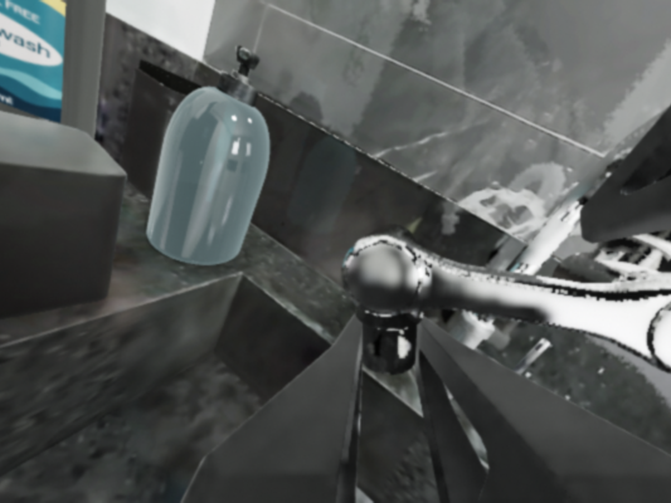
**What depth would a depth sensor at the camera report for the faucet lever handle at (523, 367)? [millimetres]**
204

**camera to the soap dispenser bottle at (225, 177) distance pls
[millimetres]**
209

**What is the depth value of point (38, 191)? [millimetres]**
130

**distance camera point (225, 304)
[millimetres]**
271

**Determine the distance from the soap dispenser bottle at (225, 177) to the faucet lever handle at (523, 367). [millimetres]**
288

